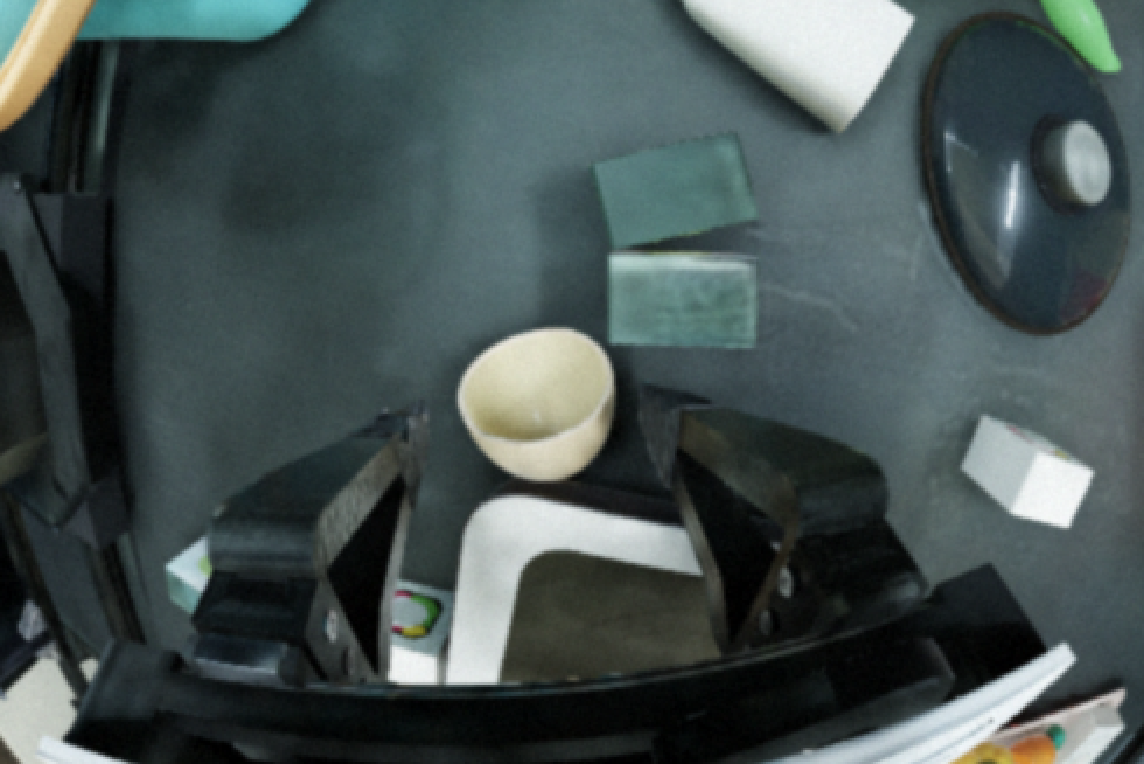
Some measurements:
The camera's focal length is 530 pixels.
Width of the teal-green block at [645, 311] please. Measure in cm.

About 2.2 centimeters, judging by the image.

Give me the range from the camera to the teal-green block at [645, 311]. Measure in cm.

It's roughly 12.1 centimeters from the lens.

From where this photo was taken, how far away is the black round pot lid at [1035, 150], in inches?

Around 3.8 inches.

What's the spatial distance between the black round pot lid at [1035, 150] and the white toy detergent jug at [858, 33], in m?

Estimated: 0.079 meters.

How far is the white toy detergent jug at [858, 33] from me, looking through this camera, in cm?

About 9.5 centimeters.

